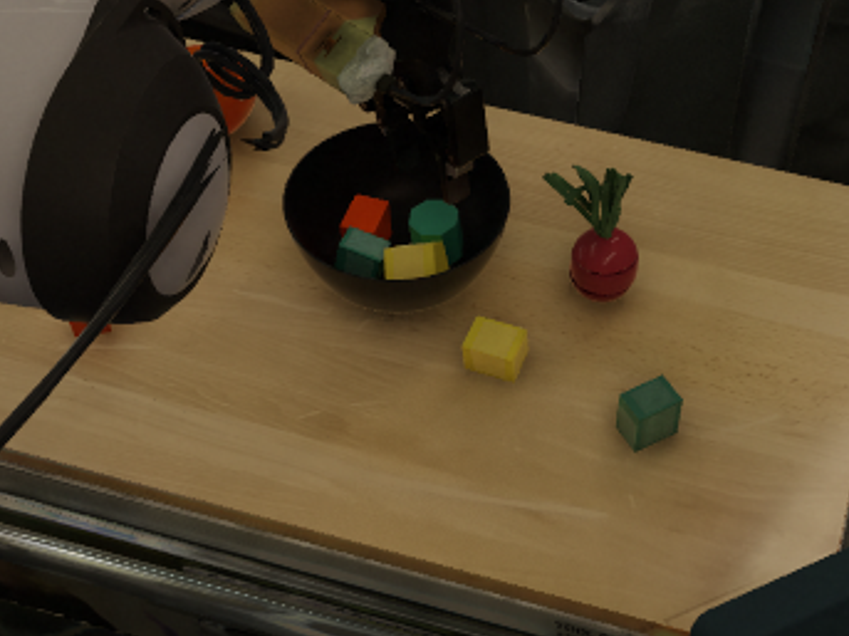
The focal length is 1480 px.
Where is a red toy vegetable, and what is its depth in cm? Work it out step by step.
Location: (610, 251)
Opposite edges: (587, 170), (591, 271)
Apparent size = sqrt((591 - 587)**2 + (271 - 170)**2) = 101 px
Actual size ~ 7.5 cm
Depth = focal length * actual size / apparent size = 1480 * 7.5 / 101 = 109.9 cm
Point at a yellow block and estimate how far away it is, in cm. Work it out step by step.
Location: (496, 350)
Opposite edges: (465, 340), (524, 357)
Apparent size = sqrt((524 - 465)**2 + (357 - 340)**2) = 61 px
Actual size ~ 4.5 cm
Depth = focal length * actual size / apparent size = 1480 * 4.5 / 61 = 109.2 cm
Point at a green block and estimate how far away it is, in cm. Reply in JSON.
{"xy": [662, 402], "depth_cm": 103.6}
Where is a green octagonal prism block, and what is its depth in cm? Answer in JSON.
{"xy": [446, 216], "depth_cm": 112.9}
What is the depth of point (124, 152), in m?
0.50
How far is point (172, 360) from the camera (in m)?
1.10
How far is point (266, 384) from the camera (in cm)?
108.5
